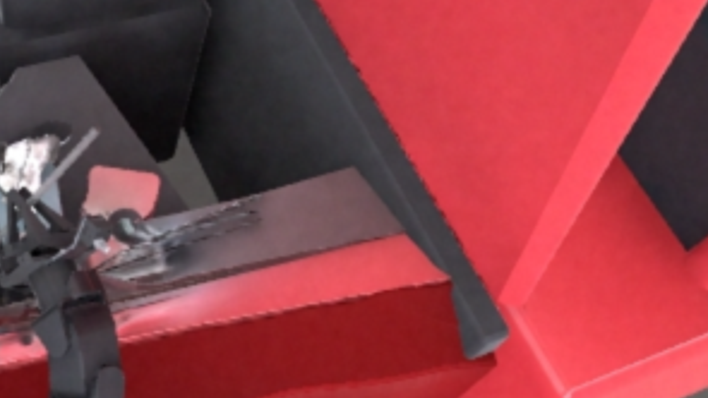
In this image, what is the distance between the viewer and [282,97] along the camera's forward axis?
1.759 metres

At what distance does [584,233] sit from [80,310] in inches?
33.31

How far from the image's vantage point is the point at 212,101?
80.85 inches

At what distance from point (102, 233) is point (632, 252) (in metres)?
0.899

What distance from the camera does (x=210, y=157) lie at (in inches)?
84.70

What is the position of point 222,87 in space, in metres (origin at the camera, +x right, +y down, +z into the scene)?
(-0.277, -0.234, 1.988)

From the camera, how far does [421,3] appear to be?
3.860 ft

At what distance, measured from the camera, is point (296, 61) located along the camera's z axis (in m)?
1.675

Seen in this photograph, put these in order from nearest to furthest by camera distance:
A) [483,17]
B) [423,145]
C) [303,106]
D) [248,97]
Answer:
[483,17], [423,145], [303,106], [248,97]

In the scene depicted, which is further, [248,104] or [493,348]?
[248,104]

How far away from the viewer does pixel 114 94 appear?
187.7 centimetres

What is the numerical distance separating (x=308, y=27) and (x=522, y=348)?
0.632 meters

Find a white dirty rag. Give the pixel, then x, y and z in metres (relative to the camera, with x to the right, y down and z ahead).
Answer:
(22, 169), at (-0.493, -0.046, 1.373)

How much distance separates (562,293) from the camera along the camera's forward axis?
147.4 cm

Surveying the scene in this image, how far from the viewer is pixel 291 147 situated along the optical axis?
177.9cm

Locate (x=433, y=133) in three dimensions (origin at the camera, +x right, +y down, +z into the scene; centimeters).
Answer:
(10.4, -8.9, 133.9)

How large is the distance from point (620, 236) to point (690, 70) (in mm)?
265

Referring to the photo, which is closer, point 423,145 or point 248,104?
point 423,145
